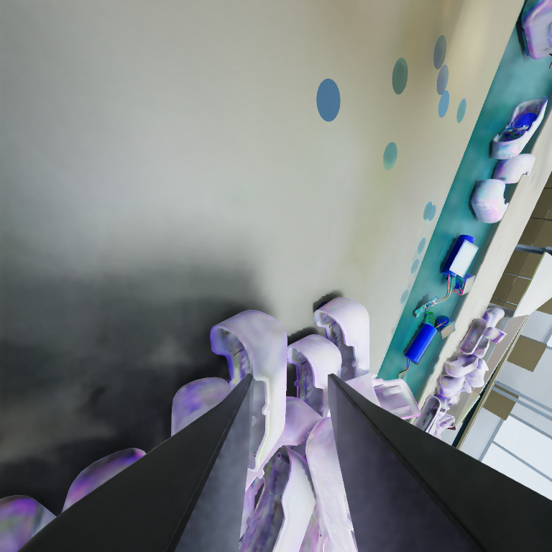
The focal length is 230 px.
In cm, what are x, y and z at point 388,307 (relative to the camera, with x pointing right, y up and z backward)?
(11.5, -3.3, -23.3)

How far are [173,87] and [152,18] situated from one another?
1.6cm

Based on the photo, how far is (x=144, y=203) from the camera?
0.080 m

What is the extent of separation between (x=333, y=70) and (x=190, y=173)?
0.086 m

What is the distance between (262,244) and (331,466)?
116mm

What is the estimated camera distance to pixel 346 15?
103 millimetres

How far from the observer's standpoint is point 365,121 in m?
0.131

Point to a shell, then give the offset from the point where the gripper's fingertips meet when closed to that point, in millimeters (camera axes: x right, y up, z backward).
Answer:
[486,210], offset (275, 134, -208)

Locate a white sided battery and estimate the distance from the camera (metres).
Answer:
(463, 253), 0.309 metres

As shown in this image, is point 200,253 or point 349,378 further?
point 349,378

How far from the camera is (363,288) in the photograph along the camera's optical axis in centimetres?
19.0

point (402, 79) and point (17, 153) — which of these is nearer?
point (17, 153)

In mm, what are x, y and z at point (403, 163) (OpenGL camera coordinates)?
(93, 82, -167)

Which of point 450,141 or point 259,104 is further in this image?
point 450,141

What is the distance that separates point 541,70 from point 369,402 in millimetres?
529

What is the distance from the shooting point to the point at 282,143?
10.4 centimetres

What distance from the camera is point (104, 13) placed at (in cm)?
6.1

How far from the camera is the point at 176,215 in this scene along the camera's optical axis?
0.087 meters

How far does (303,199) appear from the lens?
0.122 meters
